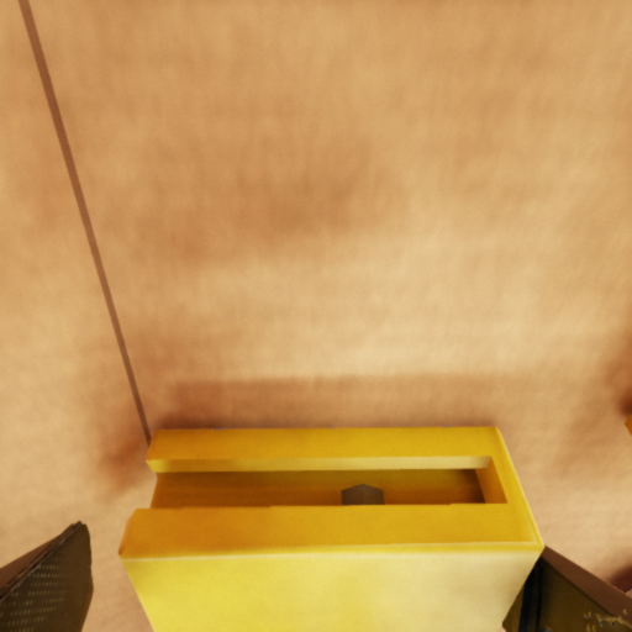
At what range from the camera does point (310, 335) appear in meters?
0.08

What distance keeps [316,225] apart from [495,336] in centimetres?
3.4

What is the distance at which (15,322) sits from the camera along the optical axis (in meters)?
0.07

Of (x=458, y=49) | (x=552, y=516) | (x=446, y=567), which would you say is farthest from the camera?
(x=552, y=516)

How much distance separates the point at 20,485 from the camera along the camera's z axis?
0.09 m

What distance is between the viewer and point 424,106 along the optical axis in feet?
0.19

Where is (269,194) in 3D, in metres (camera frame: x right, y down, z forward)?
(-0.006, -0.015, 0.064)

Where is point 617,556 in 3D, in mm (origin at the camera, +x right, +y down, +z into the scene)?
(73, 58, 122)

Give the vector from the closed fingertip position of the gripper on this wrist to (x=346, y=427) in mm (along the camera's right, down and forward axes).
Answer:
(7, -24, 1)

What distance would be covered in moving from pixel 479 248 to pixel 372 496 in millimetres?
46

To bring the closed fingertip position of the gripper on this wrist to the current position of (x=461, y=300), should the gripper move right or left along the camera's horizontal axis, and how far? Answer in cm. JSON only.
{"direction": "right", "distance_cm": 2.3}

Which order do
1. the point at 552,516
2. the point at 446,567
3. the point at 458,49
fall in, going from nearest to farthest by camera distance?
the point at 458,49
the point at 446,567
the point at 552,516

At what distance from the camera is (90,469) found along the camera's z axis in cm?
9.0

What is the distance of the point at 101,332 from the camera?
75mm

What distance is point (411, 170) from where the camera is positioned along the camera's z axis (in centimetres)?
6.2

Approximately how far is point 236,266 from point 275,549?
4.1cm

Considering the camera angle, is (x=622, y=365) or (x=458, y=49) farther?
(x=622, y=365)

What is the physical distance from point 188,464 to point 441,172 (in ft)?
0.20

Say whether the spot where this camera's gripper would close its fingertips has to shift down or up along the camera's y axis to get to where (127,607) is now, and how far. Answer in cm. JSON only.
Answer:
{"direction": "down", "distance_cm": 2.5}

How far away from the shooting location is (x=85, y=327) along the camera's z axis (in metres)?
0.07

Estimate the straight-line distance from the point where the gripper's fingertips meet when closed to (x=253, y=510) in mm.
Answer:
22

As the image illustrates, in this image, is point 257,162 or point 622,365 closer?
point 257,162

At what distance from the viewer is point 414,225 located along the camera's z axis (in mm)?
67

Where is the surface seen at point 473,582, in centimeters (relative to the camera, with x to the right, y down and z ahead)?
(2.4, 4.1, 7.7)

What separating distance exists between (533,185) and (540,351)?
29mm

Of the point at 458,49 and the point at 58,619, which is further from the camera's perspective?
the point at 58,619
